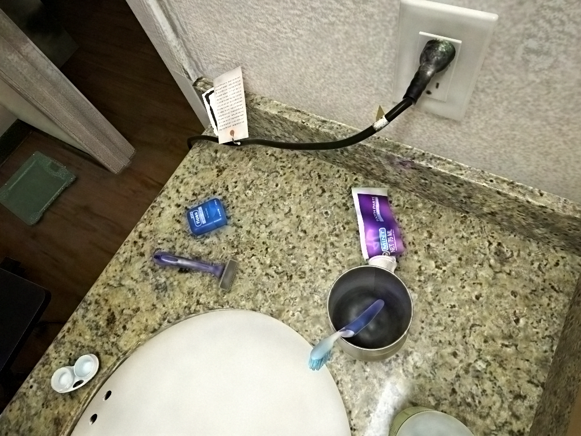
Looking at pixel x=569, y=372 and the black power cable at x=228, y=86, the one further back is the black power cable at x=228, y=86.
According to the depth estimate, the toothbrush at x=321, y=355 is eleven inches from the camera.
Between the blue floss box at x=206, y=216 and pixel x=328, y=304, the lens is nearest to pixel x=328, y=304.
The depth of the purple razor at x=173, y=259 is twenty inches.
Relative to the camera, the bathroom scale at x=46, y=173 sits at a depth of seventy inches.
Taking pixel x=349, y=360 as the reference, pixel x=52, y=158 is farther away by fifty-five inches.
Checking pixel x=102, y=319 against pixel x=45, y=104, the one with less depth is pixel x=102, y=319.
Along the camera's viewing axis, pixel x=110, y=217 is sixty-four inches out.
